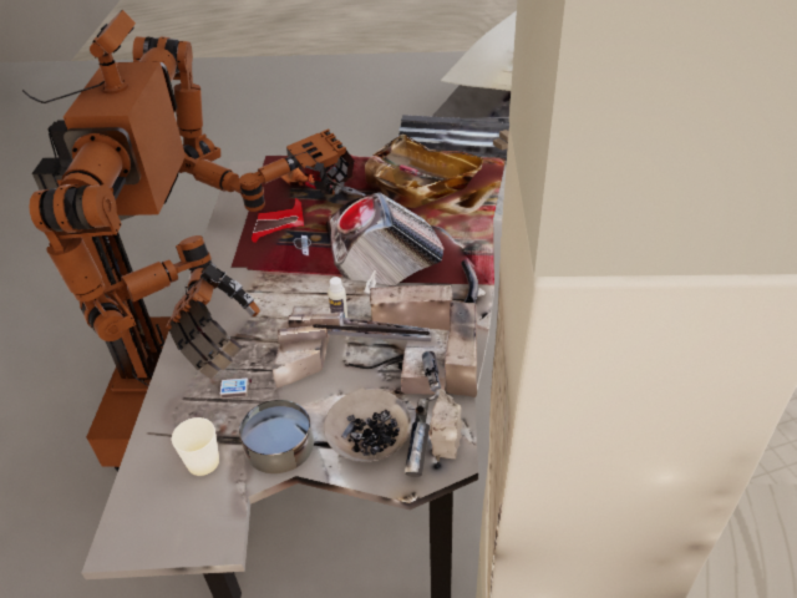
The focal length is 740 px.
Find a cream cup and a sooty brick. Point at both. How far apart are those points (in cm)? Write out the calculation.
Cream cup: pixel (199, 445), depth ~ 174.8 cm
Sooty brick: pixel (462, 340), depth ~ 183.5 cm
Gap in the image plane ~ 67.2 cm
Depth gap = 183.5 - 174.8 = 8.7 cm
Total distance = sqrt(gap in the image plane**2 + depth gap**2) = sqrt(67.2**2 + 8.7**2) = 67.8 cm
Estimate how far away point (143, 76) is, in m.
1.941
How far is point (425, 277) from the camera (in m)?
2.188
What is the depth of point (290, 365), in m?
1.866
